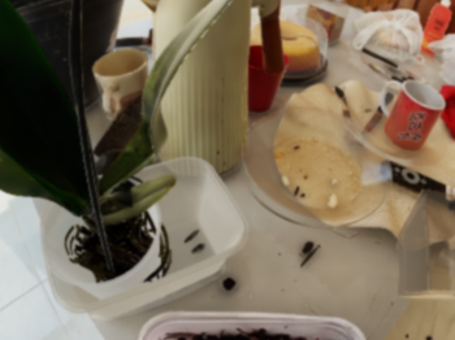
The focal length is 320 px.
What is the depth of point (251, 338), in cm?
27.8
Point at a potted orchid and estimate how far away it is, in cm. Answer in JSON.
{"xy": [1, 55], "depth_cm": 18.1}
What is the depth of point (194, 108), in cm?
34.8
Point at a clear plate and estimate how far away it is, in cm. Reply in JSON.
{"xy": [367, 175], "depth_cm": 46.9}
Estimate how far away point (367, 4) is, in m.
1.045
